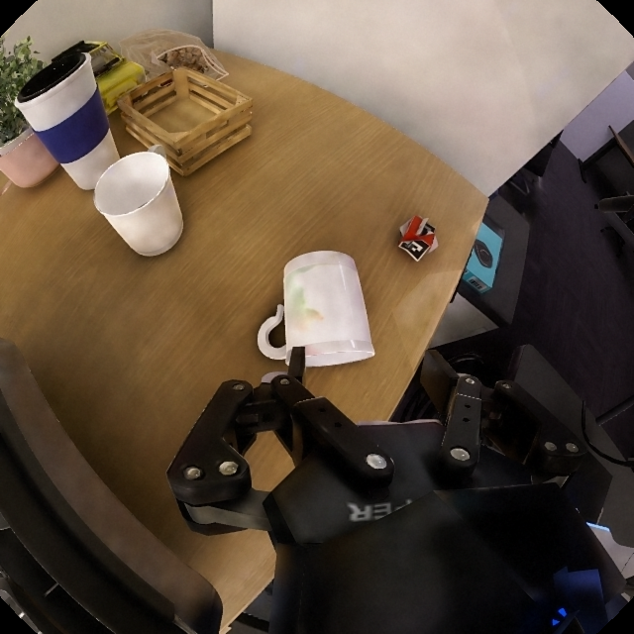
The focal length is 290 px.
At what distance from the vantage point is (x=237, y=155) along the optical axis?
0.314 metres

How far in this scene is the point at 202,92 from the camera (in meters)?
0.298

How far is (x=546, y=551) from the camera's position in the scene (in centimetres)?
2.3

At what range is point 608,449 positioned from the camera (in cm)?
37.5

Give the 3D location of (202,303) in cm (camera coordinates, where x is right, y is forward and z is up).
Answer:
(-10.9, 26.2, 1.3)

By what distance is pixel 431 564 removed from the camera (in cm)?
2.8

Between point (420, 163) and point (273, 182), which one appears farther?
point (420, 163)

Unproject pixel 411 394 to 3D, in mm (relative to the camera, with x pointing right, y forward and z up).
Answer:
(372, 1077, -306)

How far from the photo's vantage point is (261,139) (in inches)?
12.89

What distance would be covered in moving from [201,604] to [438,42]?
663mm

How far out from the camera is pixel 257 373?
0.838 ft

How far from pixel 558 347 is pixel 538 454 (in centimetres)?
185.6

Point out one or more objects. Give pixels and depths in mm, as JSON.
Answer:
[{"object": "white cup", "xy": [131, 201], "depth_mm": 245}, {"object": "white mug", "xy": [338, 316], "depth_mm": 210}, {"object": "dish rack", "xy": [138, 554], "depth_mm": 119}, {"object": "white tumbler", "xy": [80, 110], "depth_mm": 164}, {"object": "wooden crate", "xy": [188, 120], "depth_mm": 312}]

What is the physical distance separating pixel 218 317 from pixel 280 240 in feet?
0.335

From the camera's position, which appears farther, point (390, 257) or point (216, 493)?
point (390, 257)

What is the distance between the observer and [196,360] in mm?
248

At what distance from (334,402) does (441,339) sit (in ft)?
2.261

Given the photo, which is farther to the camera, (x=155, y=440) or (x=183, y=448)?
(x=155, y=440)
